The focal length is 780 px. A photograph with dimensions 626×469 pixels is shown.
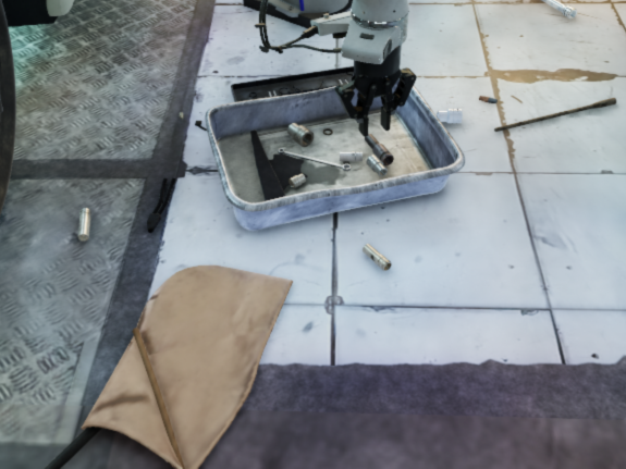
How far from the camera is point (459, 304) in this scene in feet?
3.63

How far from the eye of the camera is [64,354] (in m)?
1.05

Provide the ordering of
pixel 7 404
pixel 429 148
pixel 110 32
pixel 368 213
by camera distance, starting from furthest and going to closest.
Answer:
pixel 110 32 > pixel 429 148 > pixel 368 213 > pixel 7 404

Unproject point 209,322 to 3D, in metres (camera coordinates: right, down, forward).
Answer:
(-0.143, 0.122, 1.078)

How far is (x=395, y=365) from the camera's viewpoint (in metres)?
1.03

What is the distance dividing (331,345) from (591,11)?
1.09m

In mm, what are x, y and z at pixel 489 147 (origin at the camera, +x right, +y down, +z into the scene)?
(307, -152, 1370)

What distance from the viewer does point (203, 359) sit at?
1.03 m

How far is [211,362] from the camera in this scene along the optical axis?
3.374 feet

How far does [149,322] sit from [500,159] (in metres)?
0.66

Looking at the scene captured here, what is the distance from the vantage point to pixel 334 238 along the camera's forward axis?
120.7 centimetres

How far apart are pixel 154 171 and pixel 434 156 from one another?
1.568ft

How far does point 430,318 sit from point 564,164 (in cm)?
42.7

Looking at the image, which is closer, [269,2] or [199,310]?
[199,310]

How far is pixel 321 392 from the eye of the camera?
100.0cm

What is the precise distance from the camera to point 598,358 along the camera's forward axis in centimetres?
103.7
